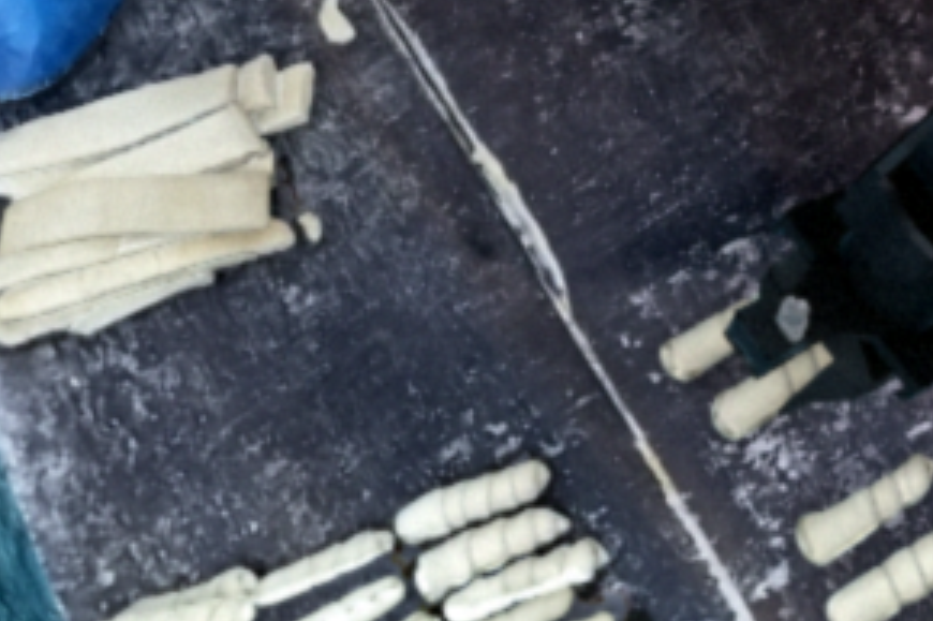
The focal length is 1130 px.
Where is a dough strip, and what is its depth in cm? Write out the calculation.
Position in the image: (213, 207)
Edge pixels: (3, 221), (270, 194)
Size in pixels = sqrt((270 - 3)**2 + (221 - 194)**2) = 268 px
True size ~ 16.6 cm
Distance from the camera = focal length * true size / size in pixels = 1130 * 16.6 / 268 = 70.0 cm
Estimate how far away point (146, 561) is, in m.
0.64
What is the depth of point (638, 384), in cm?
62.4
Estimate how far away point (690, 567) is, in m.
0.59
